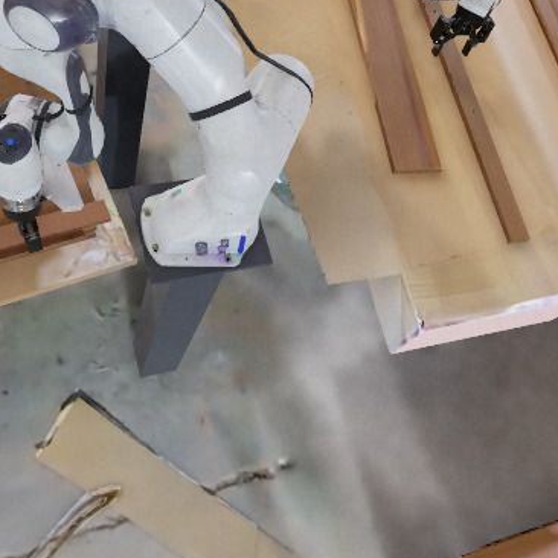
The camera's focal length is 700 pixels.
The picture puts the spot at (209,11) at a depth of 3 feet.
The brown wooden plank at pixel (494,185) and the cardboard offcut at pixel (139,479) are 4 feet apart.
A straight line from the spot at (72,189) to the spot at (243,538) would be 4 feet long.
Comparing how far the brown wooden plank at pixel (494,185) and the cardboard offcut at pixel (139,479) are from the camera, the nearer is the brown wooden plank.
